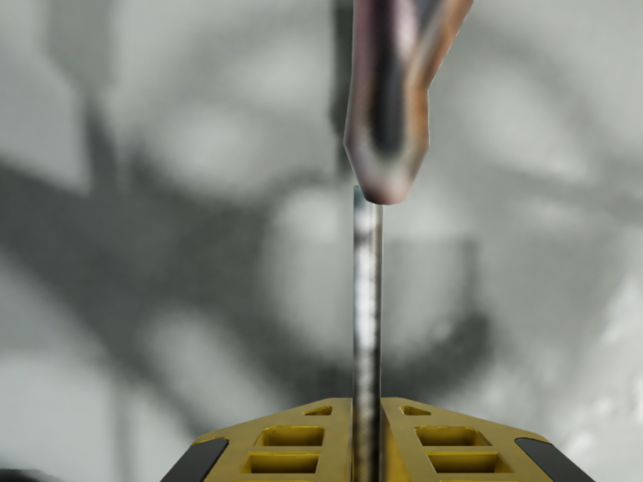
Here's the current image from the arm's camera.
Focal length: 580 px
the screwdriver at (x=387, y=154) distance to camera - 9.2 cm
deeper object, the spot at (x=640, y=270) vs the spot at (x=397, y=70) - The spot at (x=640, y=270)
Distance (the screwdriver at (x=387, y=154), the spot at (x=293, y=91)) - 8.4 cm
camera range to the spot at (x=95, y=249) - 17.7 cm
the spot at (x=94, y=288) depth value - 18.0 cm
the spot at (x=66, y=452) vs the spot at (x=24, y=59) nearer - The spot at (x=24, y=59)
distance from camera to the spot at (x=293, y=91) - 16.9 cm
